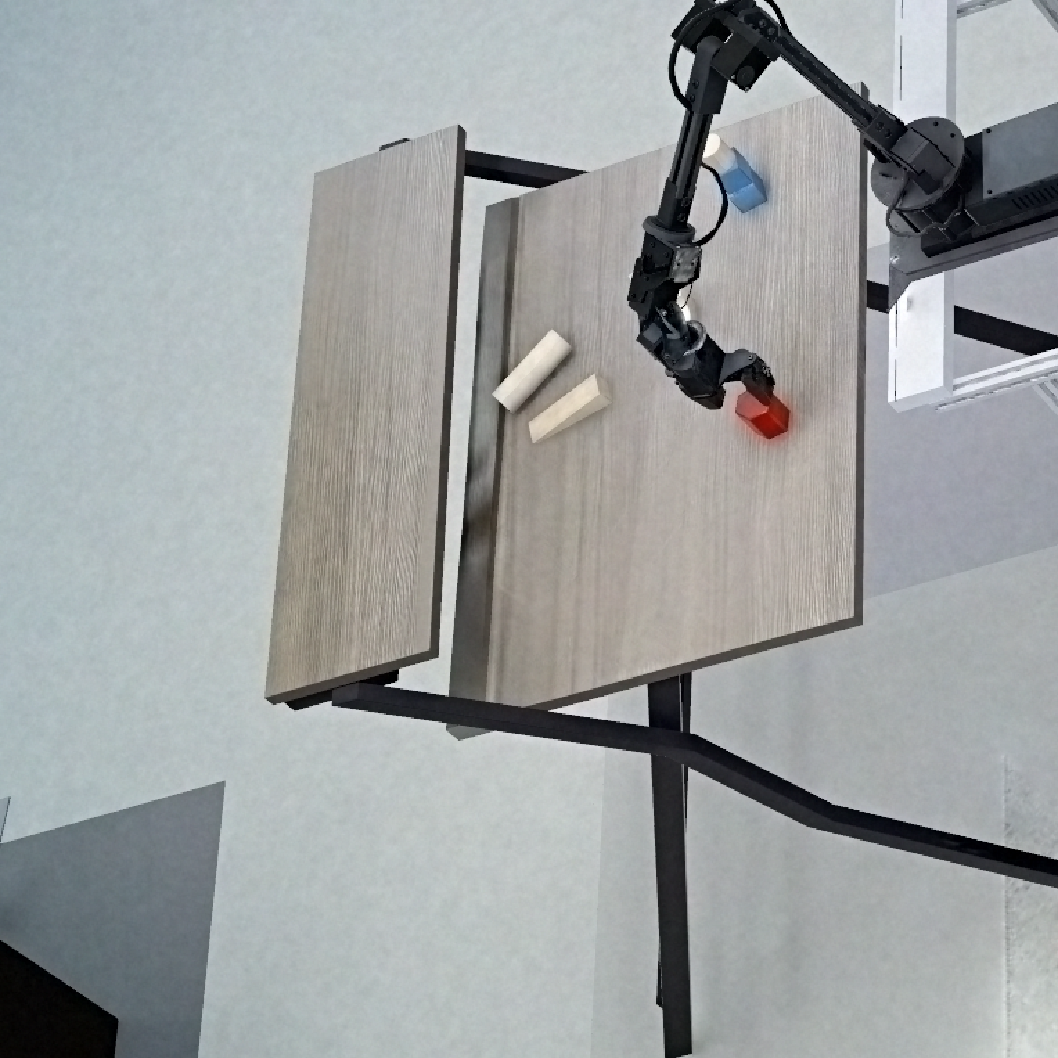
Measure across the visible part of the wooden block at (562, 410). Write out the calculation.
Physical size ≈ 9.6 cm
Edges: (529, 429), (608, 385)
Size in pixels = √((608 − 529)² + (429 − 385)²) = 90 px
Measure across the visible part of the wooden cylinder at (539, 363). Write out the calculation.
Physical size ≈ 9.1 cm
Edges: (502, 404), (563, 338)
Size in pixels = √((563 − 502)² + (404 − 338)²) = 90 px
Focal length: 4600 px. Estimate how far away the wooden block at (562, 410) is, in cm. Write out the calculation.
Depth = focal length × physical size / size in pixels = 4600 × 9.6 / 90 = 490.7 cm
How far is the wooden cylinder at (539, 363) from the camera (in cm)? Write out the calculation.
Depth = focal length × physical size / size in pixels = 4600 × 9.1 / 90 = 465.1 cm
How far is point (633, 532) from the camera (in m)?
4.484
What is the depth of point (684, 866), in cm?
470.8
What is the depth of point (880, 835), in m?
4.605
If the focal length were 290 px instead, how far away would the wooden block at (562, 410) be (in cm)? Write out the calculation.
Depth = focal length × physical size / size in pixels = 290 × 9.6 / 90 = 30.9 cm
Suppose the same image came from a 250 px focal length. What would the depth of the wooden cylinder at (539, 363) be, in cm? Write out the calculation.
Depth = focal length × physical size / size in pixels = 250 × 9.1 / 90 = 25.3 cm
